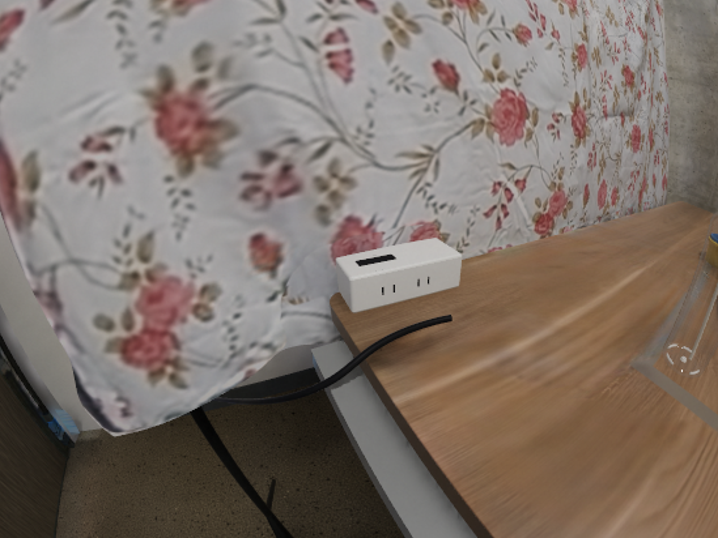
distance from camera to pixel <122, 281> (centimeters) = 22.0
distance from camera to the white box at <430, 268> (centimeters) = 32.7
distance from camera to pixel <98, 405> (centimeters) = 22.2
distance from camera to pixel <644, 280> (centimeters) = 33.0
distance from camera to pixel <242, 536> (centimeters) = 76.4
